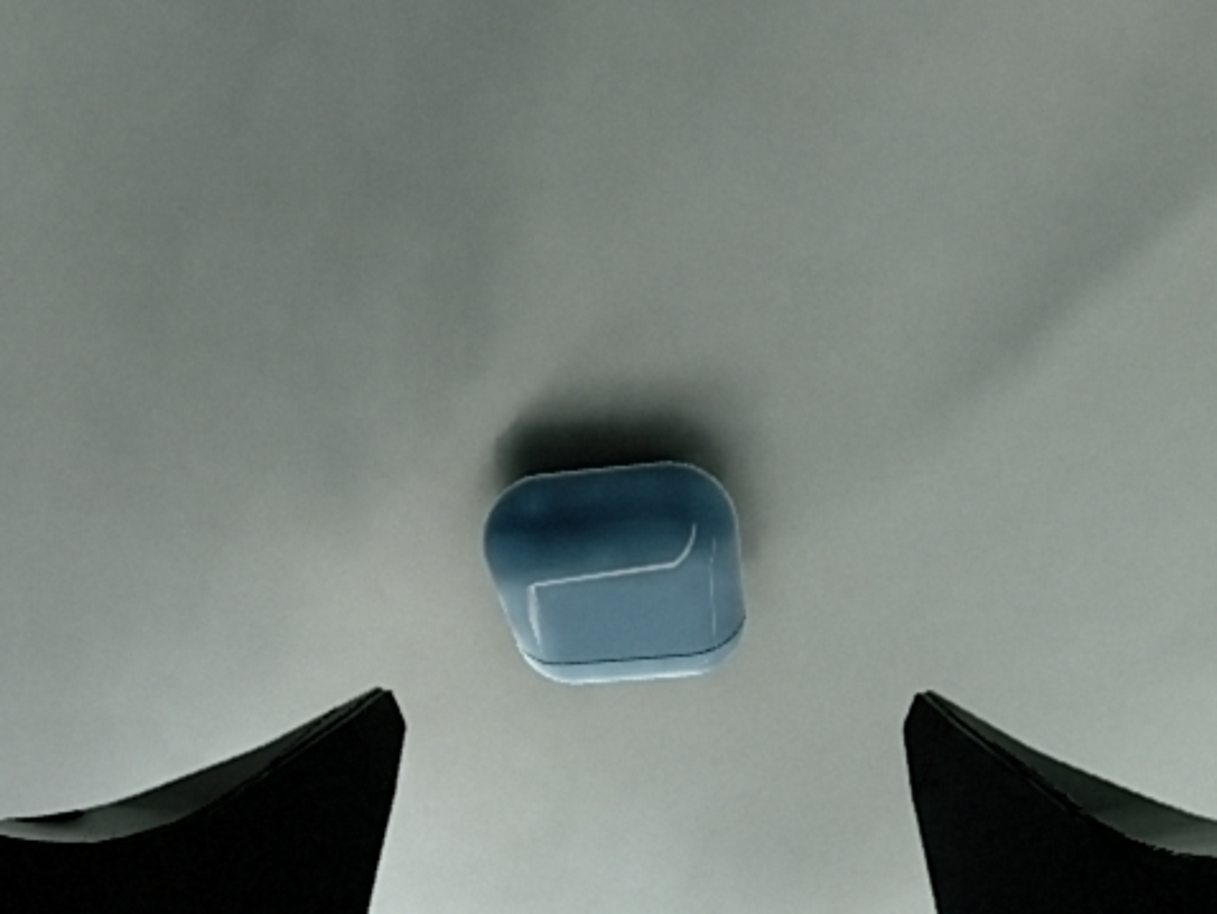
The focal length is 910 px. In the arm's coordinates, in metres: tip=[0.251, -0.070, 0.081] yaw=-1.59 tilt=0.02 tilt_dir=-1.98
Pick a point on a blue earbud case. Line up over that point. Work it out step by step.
Blue earbud case: pixel (617, 530)
Where the gripper would land: (650, 598)
Offset right in the image ≈ -0.005 m
Offset up in the image ≈ 0.013 m
Image right, in the arm's axes = (cos(yaw), sin(yaw)) = (cos(-1.59), sin(-1.59)) = (-0.019, -1.000)
Image up, in the arm's axes = (-sin(yaw), cos(yaw)) = (1.000, -0.019)
Move = offset right * image right + offset up * image up = -0.005 * (-0.019, -1.000) + 0.013 * (1.000, -0.019) = (0.013, 0.005) m
Target = tip + move = (0.251, -0.070) + (0.013, 0.005) = (0.264, -0.065) m
Distance to move = sqrt(0.013^2 + 0.005^2) = 0.014 m
Lined up before the move (within 0.02 m)? 0.014 < 0.02, so yes
